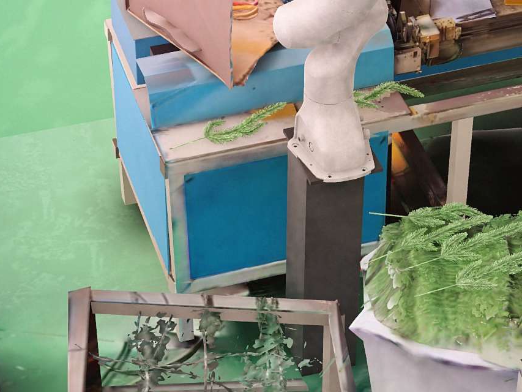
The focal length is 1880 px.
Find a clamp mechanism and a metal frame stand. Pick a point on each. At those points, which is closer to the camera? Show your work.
Clamp mechanism: pixel (440, 45), depth: about 472.0 cm
Metal frame stand: pixel (78, 375), depth: about 406.1 cm
Comparison: 406.1 < 472.0
Closer to the camera: metal frame stand
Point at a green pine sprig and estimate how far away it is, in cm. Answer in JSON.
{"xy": [404, 246], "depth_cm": 419.8}
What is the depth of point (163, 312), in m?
4.276
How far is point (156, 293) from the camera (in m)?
4.290
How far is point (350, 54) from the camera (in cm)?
408.7
